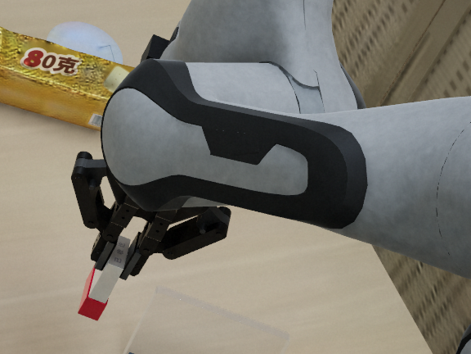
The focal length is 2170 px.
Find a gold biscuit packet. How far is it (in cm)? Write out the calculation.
Position in the image: (74, 100)
Endpoints: (35, 112), (55, 43)
Size in the image = √((55 − 35)² + (112 − 43)²) = 72 px
Actual size ≈ 6.9 cm
Depth = focal length × actual size ÷ size in the image = 2170 × 6.9 ÷ 72 = 208.0 cm
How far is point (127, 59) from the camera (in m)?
2.131
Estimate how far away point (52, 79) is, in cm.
200.5
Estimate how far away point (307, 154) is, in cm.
128.3
